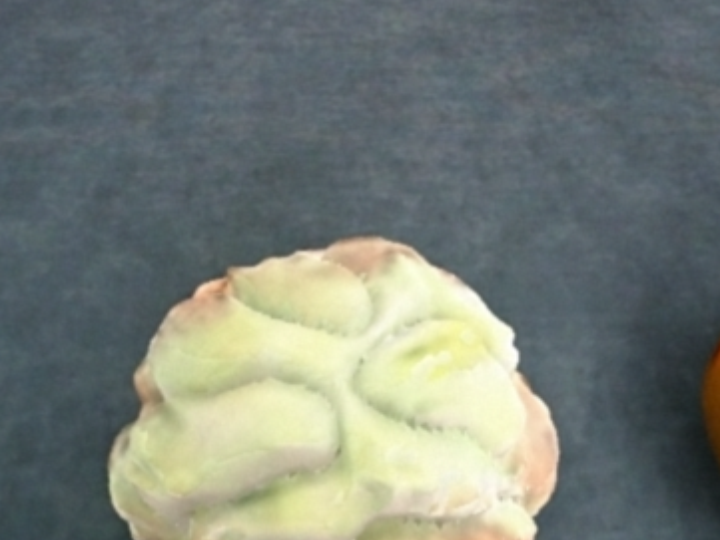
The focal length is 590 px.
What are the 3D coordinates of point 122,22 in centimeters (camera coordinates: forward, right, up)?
(39.7, -15.0, 15.4)

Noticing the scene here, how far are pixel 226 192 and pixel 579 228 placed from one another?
174 millimetres

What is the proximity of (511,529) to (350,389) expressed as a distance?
5.0cm

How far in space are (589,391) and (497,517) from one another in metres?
0.116

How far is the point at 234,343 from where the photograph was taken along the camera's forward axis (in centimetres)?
14.2

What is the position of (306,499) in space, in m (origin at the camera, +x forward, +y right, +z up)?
(0.121, -0.011, -0.049)

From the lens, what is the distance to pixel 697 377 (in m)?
0.238

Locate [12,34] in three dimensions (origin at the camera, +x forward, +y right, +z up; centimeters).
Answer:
(38.8, -21.6, 14.4)

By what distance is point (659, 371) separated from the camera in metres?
0.240

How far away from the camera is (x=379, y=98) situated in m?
0.349

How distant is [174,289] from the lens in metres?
0.266

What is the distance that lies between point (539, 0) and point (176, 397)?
375 mm

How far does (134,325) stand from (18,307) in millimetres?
53

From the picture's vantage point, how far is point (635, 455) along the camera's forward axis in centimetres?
21.8

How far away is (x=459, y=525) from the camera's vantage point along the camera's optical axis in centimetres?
13.0

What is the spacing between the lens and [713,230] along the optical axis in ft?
0.944

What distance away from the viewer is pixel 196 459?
5.03 inches
